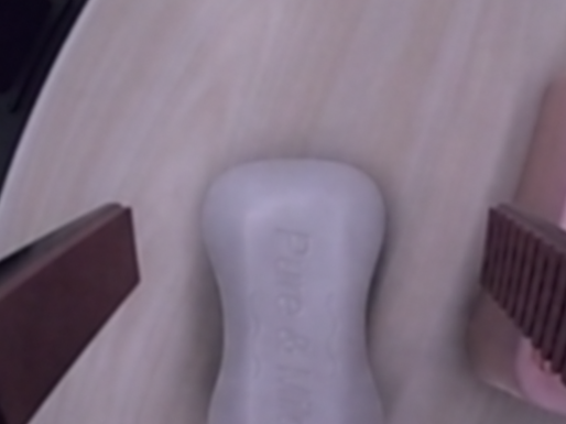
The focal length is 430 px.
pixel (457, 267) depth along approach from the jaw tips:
2.0 cm.
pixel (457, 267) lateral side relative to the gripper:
Right.
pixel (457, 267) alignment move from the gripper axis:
Right by 4.9 cm, then down by 2.0 cm.
